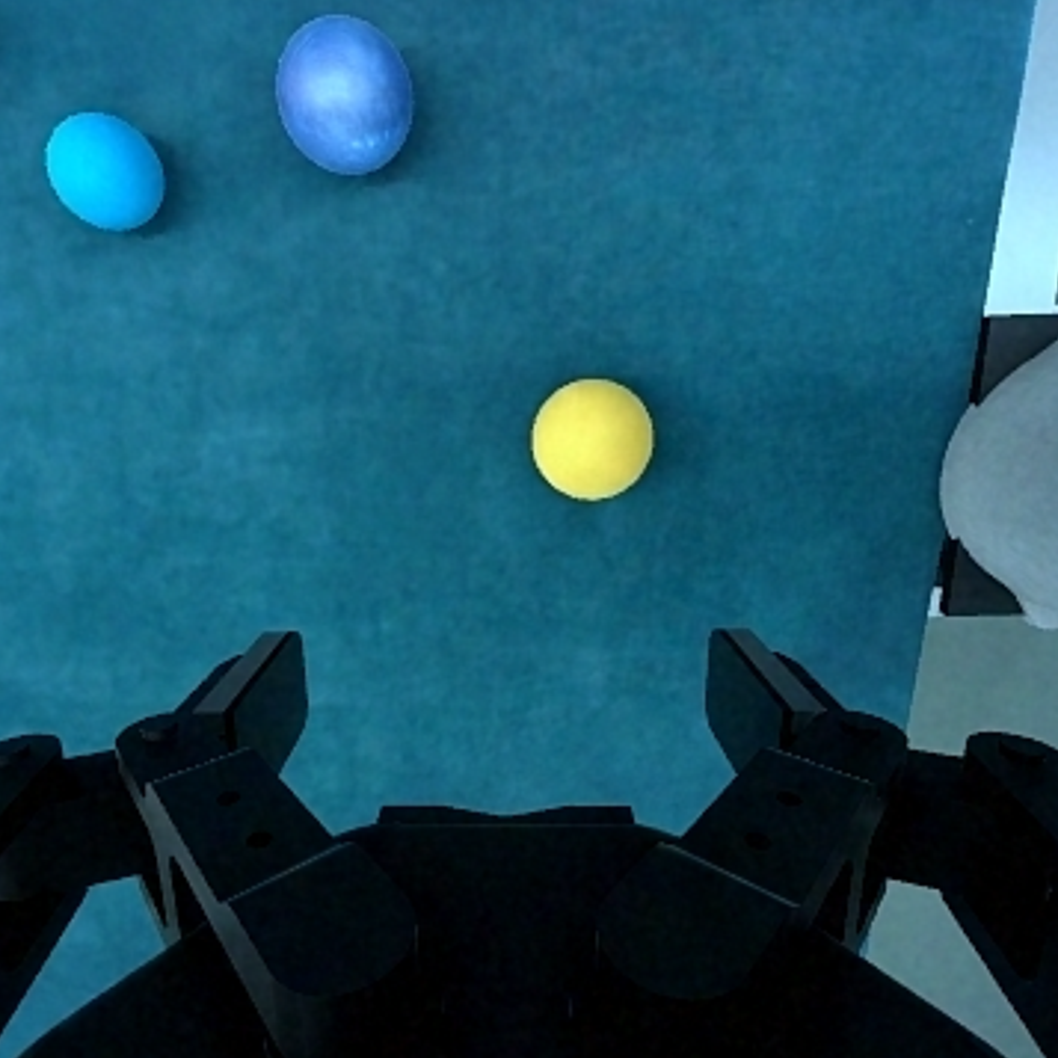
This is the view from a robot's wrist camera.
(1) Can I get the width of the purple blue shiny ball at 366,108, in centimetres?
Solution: approx. 6.0 cm
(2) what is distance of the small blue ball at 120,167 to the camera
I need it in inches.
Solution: approx. 12.5 in
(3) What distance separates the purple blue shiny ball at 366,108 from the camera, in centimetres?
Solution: approx. 29.8 cm
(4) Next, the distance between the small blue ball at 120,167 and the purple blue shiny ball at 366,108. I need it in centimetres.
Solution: approx. 12.0 cm
